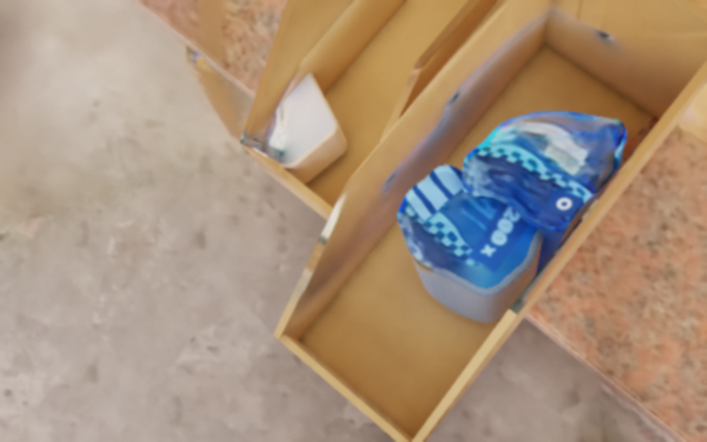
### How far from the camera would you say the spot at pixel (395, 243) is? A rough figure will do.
103 centimetres

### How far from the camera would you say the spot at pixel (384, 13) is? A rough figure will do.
109 centimetres

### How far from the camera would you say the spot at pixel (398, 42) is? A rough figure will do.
110 centimetres

